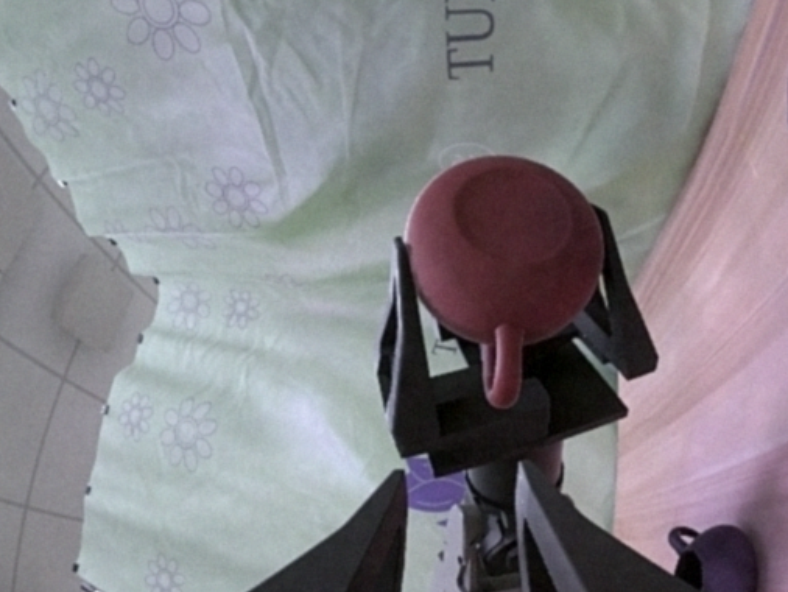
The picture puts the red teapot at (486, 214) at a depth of 0.157 m.
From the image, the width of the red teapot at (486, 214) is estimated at 0.074 m.
